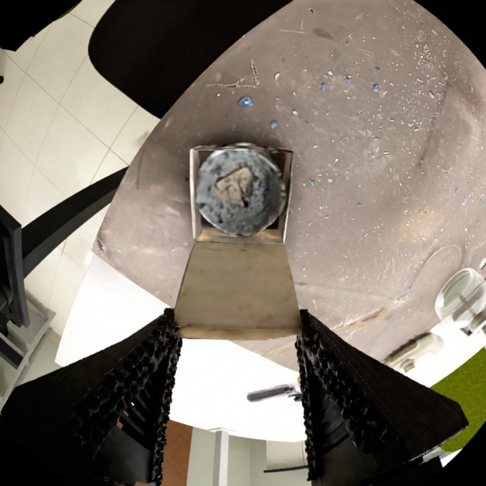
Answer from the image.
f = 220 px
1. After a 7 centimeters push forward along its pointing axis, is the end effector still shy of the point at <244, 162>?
Nope.
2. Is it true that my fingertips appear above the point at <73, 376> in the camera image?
Yep.
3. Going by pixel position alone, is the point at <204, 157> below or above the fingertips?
In the photo, the point at <204, 157> is above the fingertips.
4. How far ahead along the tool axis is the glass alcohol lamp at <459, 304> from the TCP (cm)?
About 3.8 centimeters.
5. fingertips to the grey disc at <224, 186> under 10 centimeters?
Yep.
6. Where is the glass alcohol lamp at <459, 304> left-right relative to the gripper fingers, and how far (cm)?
It's 22.3 centimeters right.
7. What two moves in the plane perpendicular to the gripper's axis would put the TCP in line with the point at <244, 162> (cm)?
Move 0.2 centimeters right and 6.3 centimeters up.
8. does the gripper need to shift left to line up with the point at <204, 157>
Yep.
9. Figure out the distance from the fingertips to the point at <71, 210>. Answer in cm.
Approximately 35.7 centimeters.
